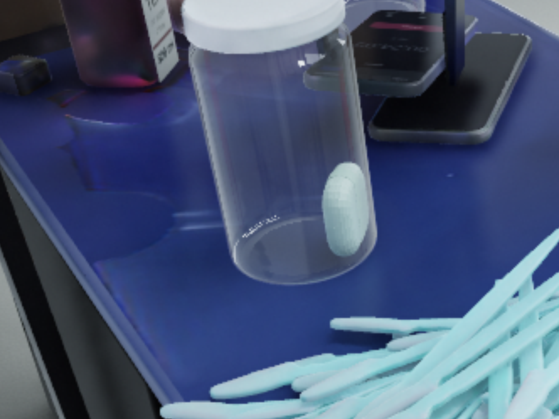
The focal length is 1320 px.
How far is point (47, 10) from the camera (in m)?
1.041
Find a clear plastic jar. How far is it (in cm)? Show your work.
Position in the image: (300, 113)
Edges: (212, 169), (365, 147)
Size in the image = √((365 - 212)² + (169 - 147)²) = 155 px
True size ≈ 8.1 cm
Distance = focal length · true size / size in the image = 1320 · 8.1 / 155 = 69.0 cm
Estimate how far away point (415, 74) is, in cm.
80.9
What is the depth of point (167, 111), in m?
0.914
